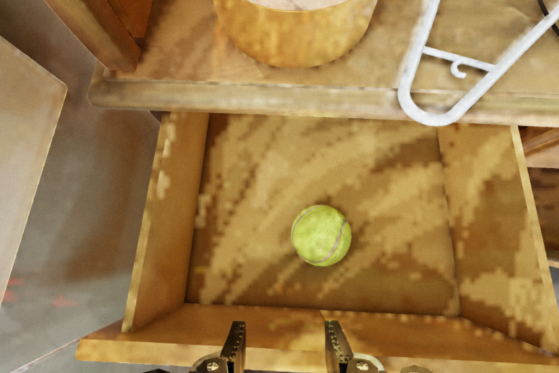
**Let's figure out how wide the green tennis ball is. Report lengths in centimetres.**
6.1 centimeters

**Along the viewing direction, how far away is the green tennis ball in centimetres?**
25.5 centimeters

